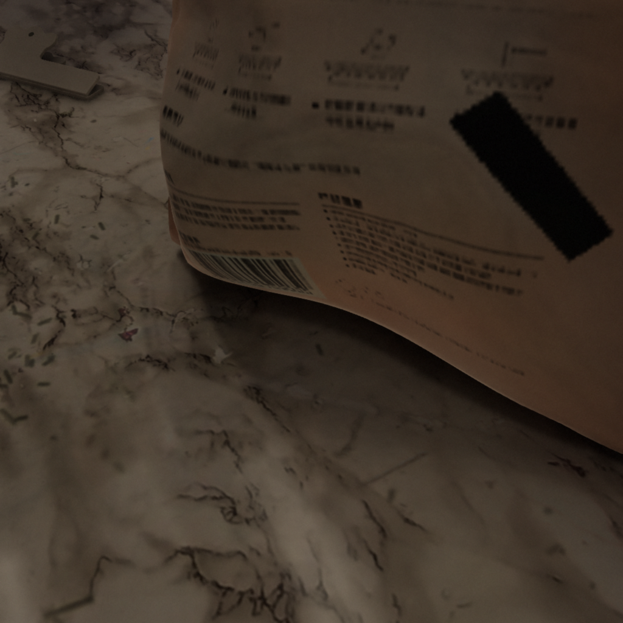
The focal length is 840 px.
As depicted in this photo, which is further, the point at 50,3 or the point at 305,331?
the point at 50,3

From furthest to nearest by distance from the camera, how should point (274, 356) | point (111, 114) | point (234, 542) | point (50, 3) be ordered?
point (50, 3) → point (111, 114) → point (274, 356) → point (234, 542)

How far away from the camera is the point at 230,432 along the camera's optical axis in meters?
0.34

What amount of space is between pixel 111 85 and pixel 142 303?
0.807 feet

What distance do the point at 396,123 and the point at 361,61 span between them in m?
0.02

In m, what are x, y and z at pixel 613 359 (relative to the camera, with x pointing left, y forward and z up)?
(-0.104, 0.292, -0.017)

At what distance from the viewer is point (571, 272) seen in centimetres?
27.2

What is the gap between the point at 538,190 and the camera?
25.9 centimetres

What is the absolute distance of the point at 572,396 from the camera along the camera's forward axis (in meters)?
0.31

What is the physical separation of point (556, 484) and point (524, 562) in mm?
39

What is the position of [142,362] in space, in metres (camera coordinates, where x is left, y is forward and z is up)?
(0.075, 0.374, -0.023)

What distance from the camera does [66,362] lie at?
1.228 feet

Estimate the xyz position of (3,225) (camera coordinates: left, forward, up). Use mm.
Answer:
(166, 457, 47)

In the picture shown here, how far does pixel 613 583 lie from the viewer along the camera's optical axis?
0.29 meters

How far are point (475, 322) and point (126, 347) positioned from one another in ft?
0.54

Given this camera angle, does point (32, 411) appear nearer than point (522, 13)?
No

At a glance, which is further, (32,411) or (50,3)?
(50,3)

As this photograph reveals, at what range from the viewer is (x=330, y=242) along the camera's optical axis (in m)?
0.32

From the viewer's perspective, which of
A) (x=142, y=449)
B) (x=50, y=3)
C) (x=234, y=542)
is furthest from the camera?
(x=50, y=3)

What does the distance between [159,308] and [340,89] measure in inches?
6.88

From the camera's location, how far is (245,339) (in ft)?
1.26

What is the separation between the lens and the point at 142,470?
1.074ft

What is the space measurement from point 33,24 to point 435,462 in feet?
1.72
